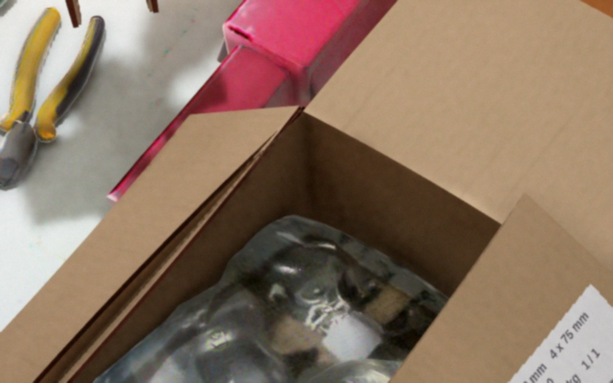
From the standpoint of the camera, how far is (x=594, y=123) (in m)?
0.628

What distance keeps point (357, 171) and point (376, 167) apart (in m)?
0.024

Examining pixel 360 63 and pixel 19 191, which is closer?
pixel 360 63

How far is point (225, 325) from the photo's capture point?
66.9 centimetres

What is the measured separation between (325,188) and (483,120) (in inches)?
5.37

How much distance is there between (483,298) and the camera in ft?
1.765

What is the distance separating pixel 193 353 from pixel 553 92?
263mm

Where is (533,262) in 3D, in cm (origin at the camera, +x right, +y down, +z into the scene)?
(11.4, 3.6, 55.1)

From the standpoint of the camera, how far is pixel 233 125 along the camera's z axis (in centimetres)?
70.5

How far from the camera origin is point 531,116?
2.083ft

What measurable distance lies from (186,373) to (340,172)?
0.520ft

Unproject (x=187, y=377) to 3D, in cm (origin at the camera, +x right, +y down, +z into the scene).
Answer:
(-7.1, 11.0, 65.2)

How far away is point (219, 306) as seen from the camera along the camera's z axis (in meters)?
0.677

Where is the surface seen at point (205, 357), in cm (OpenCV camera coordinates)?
(-6.1, 10.0, 65.8)

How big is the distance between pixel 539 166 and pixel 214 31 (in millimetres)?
359

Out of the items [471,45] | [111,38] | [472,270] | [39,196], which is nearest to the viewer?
[472,270]

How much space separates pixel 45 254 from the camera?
807 mm

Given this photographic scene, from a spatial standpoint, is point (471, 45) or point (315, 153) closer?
point (471, 45)

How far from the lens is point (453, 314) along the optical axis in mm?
531

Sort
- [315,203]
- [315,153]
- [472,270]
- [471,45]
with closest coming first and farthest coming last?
[472,270]
[471,45]
[315,153]
[315,203]

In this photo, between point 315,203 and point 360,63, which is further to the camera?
point 315,203

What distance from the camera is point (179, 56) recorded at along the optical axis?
0.883m

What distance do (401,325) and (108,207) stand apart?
0.256 m
